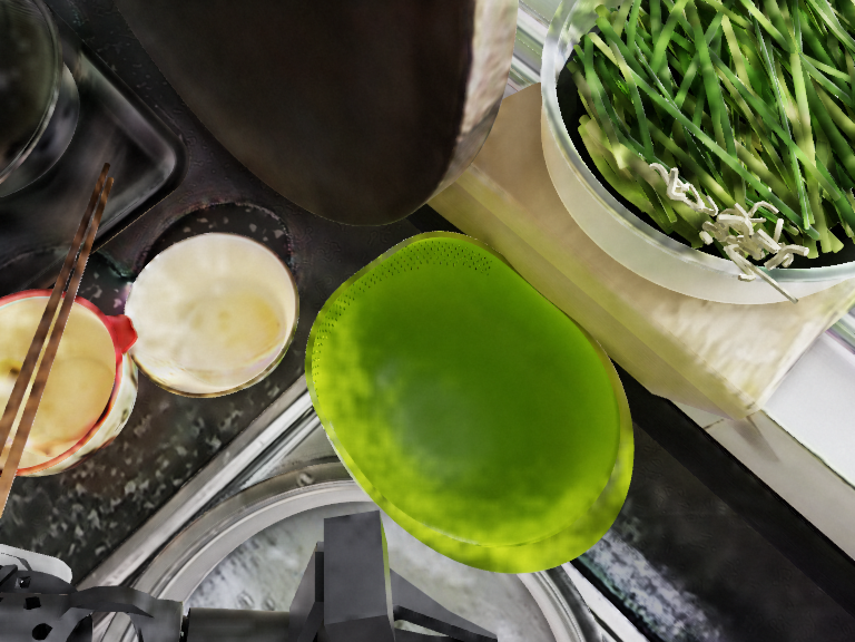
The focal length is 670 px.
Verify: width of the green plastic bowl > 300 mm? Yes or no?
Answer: no
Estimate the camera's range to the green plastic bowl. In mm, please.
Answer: approx. 482 mm
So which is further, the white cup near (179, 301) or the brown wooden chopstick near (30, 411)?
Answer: the white cup
